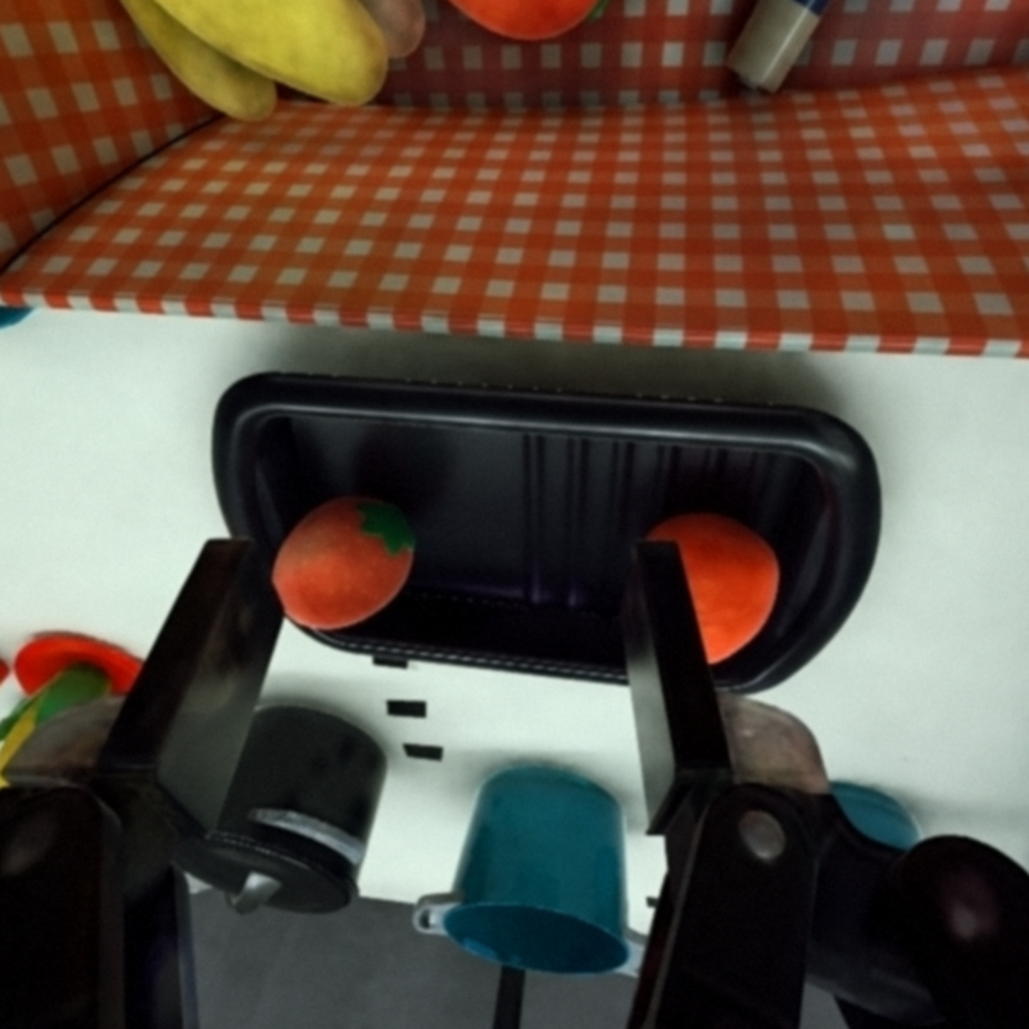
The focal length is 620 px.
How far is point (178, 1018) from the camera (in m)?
0.069
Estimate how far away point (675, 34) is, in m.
0.157
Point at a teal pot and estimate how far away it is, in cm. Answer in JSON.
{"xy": [561, 900], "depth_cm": 34.2}
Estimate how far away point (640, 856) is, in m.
0.466
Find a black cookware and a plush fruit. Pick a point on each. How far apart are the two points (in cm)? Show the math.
Black cookware: pixel (214, 867), depth ≈ 34.8 cm
Plush fruit: pixel (309, 574), depth ≈ 22.2 cm
Gap across the image ≈ 20.5 cm
Depth gap = 34.8 - 22.2 = 12.6 cm
Total distance = sqrt(gap across the image^2 + depth gap^2) = sqrt(20.5^2 + 12.6^2) = 24.1 cm
